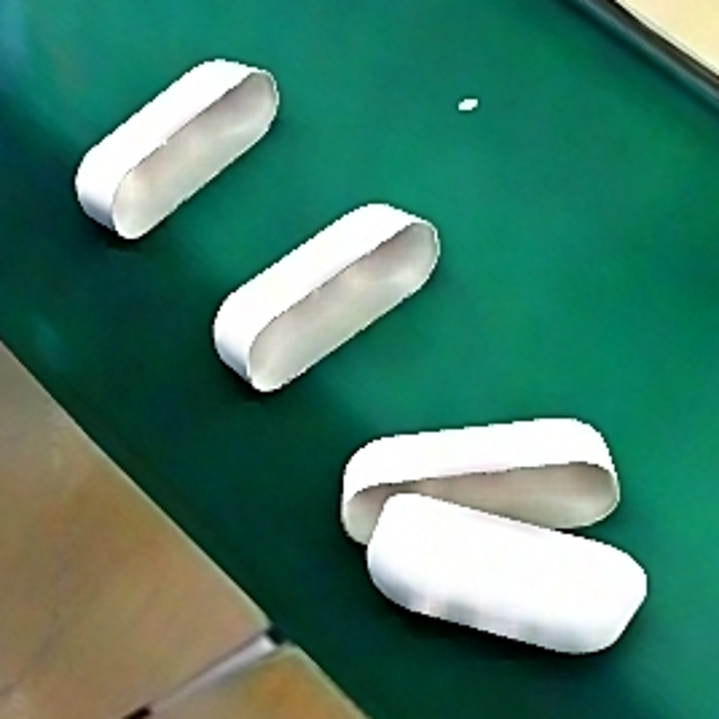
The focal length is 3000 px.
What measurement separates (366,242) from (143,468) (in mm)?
137

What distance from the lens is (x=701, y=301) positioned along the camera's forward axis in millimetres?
1297

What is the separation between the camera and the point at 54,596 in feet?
3.89

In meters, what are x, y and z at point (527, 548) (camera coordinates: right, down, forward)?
(0.065, 0.073, 1.156)

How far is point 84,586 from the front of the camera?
1.19 m

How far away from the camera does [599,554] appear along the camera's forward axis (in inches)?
45.26

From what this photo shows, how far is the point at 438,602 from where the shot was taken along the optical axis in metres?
1.16

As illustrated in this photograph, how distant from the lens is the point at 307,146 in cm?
139.9

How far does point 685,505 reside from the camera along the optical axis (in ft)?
3.98

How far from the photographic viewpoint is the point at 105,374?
130.3 cm

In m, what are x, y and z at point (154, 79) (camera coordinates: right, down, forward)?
(-0.099, -0.134, 1.447)

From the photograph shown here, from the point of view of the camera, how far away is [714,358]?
50.05 inches

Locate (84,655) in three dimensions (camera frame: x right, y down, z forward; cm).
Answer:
(-10.7, 11.5, 116.1)
